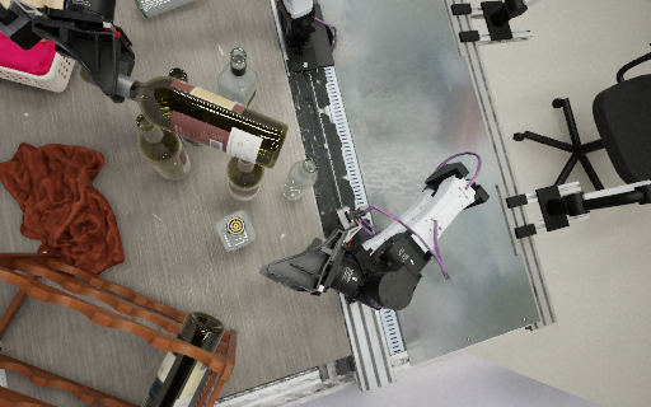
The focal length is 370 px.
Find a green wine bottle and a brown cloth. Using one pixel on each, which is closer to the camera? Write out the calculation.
Green wine bottle: pixel (248, 131), depth ≈ 51.3 cm
Brown cloth: pixel (51, 177), depth ≈ 79.2 cm
Depths: 51.3 < 79.2
Answer: green wine bottle
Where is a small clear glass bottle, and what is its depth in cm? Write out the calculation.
Pixel: (301, 178)
Edges: (287, 172), (312, 186)
Span in pixels = √((312 - 287)² + (186 - 172)²) = 29 px
Real span ≈ 5.9 cm
Depth = focal length × real span / span in pixels = 370 × 5.9 / 29 = 75.3 cm
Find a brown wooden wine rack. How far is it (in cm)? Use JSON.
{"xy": [228, 354], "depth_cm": 63.7}
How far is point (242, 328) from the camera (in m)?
0.851
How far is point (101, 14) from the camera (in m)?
0.507
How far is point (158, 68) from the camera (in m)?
0.895
